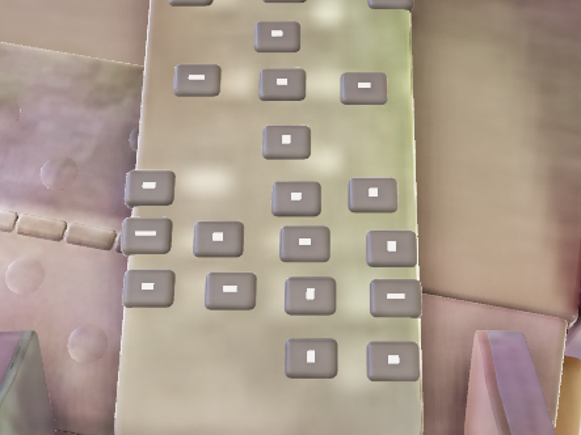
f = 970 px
What distance separates the remote control located at (245, 320) from the spot at (558, 102)? Give it in cm.
Answer:
7.0
Please verify whether the lens is less than 20 cm from the remote control located at (245, 320). True or false?
Answer:
true
Which of the spot at (9, 416) and the spot at (146, 97) is at the front, depth-wise?
Answer:
spot at (9, 416)
How far back from the lens is the spot at (558, 102)? Give it in cm.
Answer:
16.6
Is the spot at (78, 388) less than 24 cm out from the lens? True or false?
Answer:
true
Check whether the distance from the camera to the spot at (526, 185) exceeds 7.3 cm. True or false?
Answer:
true
Determine the distance from the spot at (555, 321) to the spot at (9, 416). Give it in cm.
Answer:
8.2
Give me the range from the camera to the spot at (83, 333). Give it in cm.
Answer:
15.4
